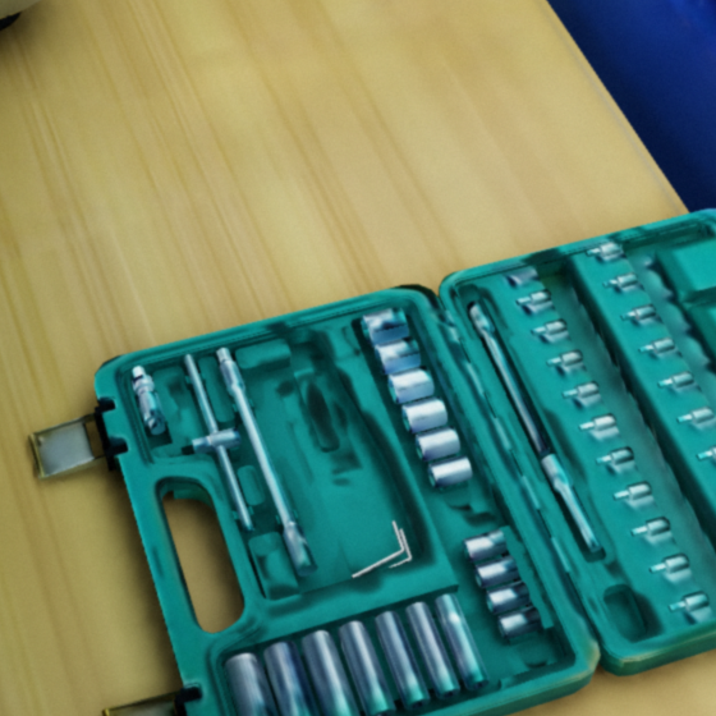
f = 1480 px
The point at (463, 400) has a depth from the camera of 799 mm.
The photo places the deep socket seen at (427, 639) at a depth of 714 mm.
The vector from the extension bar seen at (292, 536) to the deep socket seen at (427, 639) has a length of 87 mm.
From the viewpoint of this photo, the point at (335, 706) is 691 mm away.
